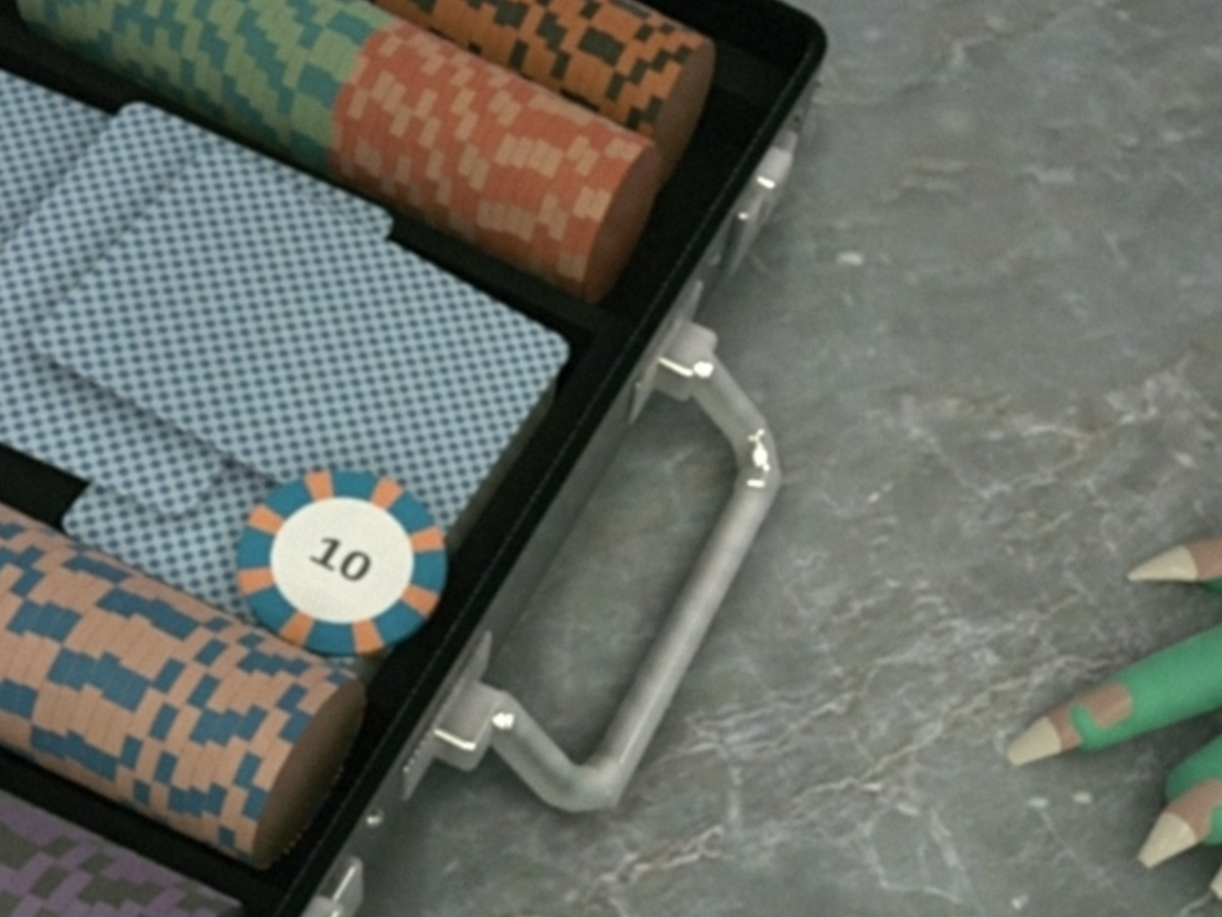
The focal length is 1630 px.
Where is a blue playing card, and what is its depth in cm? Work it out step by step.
Location: (353, 322)
Endpoints: (116, 243), (499, 455)
Apparent span = sqrt((499 - 116)^2 + (455 - 243)^2) = 438 px
True span ≈ 8.8 cm
Depth = focal length * true span / apparent span = 1630 * 8.8 / 438 = 32.7 cm
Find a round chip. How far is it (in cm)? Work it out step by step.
Location: (311, 543)
Endpoints: (236, 564), (445, 564)
Apparent span = 445 - 236 = 209 px
True span ≈ 3.9 cm
Depth = focal length * true span / apparent span = 1630 * 3.9 / 209 = 30.4 cm
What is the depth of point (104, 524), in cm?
31.5
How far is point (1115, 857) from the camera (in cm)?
36.0
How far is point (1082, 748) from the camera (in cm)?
36.3
